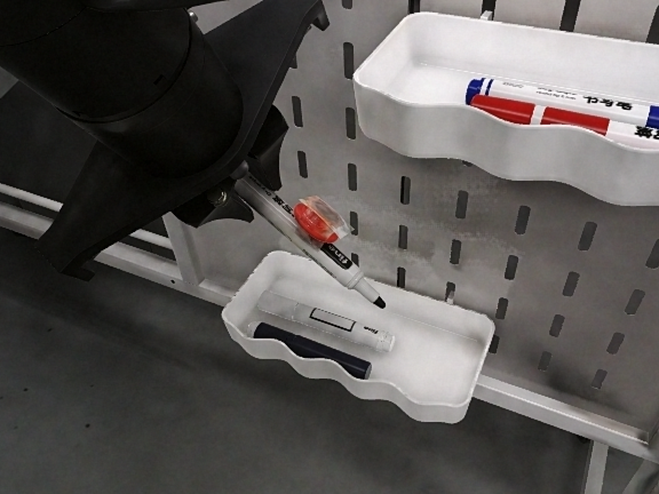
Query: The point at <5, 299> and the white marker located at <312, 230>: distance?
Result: 101.8cm.
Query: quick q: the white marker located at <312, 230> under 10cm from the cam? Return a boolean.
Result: False
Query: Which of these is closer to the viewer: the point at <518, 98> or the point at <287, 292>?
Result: The point at <518, 98>.
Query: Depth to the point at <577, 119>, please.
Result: 22.7cm.
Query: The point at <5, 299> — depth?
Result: 110.3cm.
